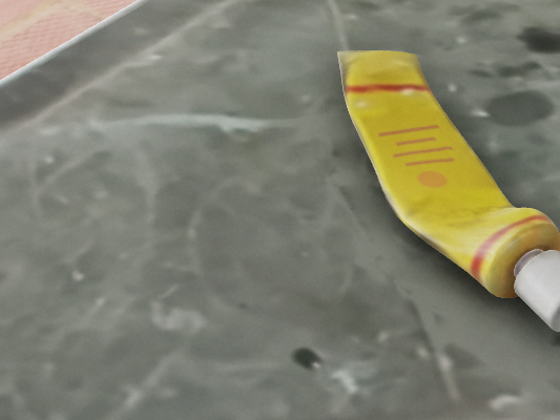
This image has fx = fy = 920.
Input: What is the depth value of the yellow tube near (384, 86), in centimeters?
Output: 23.1 cm
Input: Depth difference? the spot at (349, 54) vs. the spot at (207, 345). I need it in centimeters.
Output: 5.7 cm
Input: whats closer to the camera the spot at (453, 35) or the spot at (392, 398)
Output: The spot at (392, 398)
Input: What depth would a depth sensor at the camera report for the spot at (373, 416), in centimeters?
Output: 17.2 cm
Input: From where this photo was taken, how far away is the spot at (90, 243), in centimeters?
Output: 20.2 cm
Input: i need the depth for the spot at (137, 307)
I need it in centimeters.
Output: 19.0 cm
